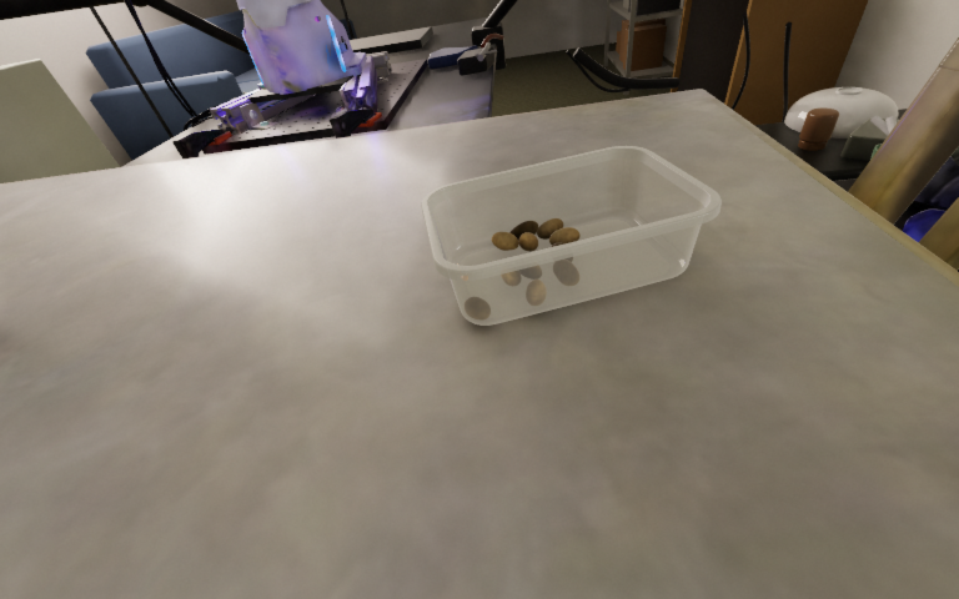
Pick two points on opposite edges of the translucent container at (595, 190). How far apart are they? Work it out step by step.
Real size ~ 15.2 cm
Edge pixels: (433, 263), (718, 195)
Apparent size = sqrt((718 - 433)**2 + (263 - 195)**2) = 293 px
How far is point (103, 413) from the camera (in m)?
0.223
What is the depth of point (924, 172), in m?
0.324
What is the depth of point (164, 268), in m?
0.339
